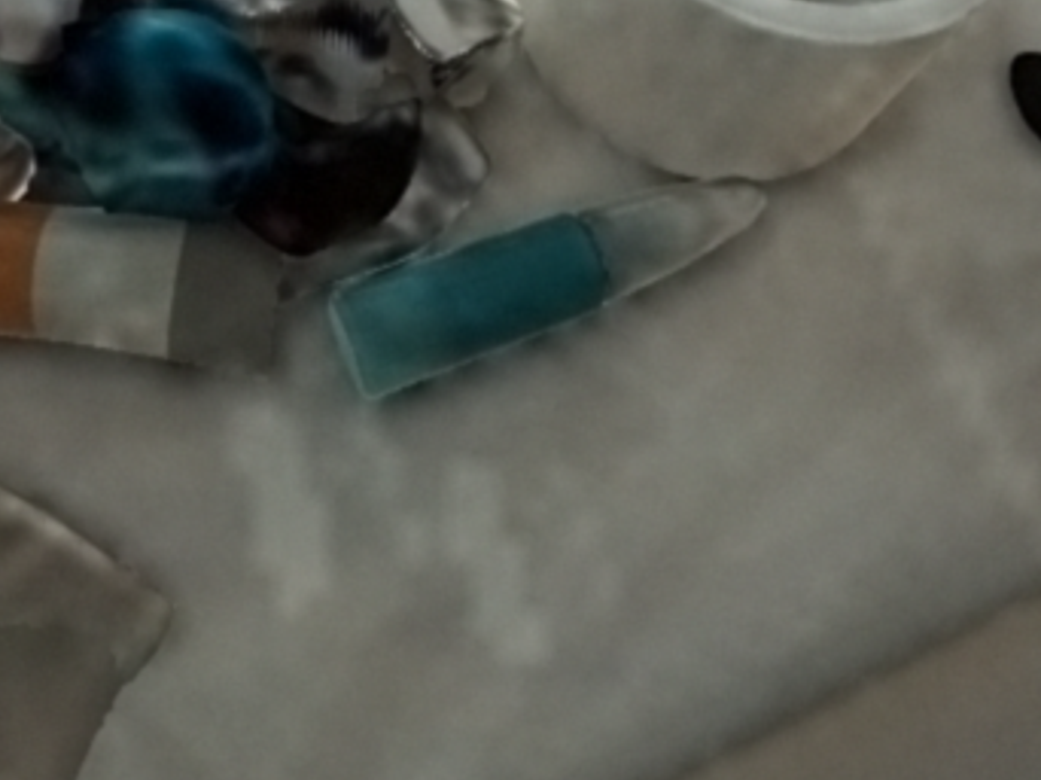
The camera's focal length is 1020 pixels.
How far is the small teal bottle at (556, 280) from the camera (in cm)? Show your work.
Actual size ≈ 2.7 cm
Endpoints: (533, 219), (572, 322)
Size in pixels = sqrt((572 - 533)^2 + (322 - 219)^2) = 110 px
Distance = focal length * actual size / size in pixels = 1020 * 2.7 / 110 = 25.0 cm
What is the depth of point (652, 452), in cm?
25.7
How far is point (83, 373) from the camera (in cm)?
23.8
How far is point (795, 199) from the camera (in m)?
0.29
